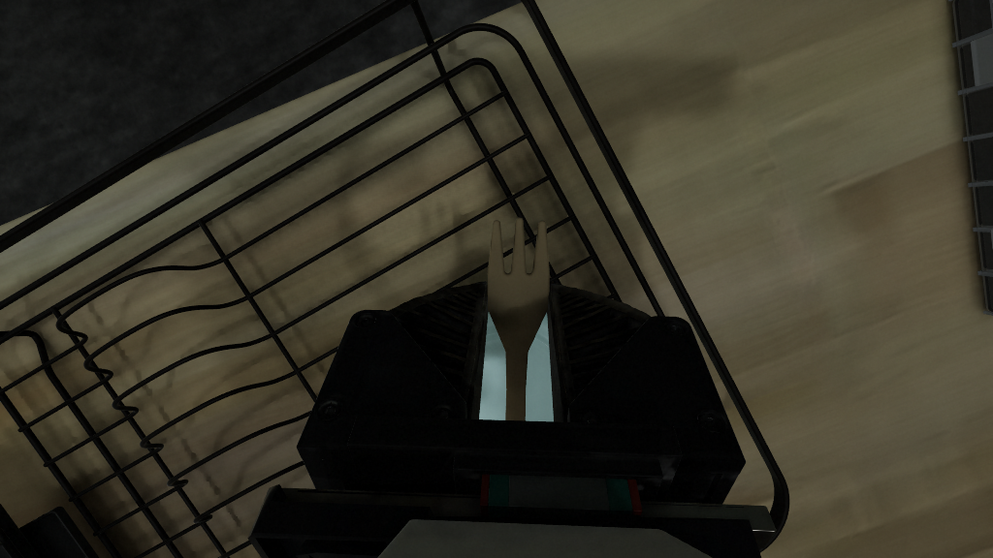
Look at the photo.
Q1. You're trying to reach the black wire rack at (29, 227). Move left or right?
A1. left

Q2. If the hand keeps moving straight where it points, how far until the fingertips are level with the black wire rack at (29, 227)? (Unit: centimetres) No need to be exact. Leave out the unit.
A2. 1

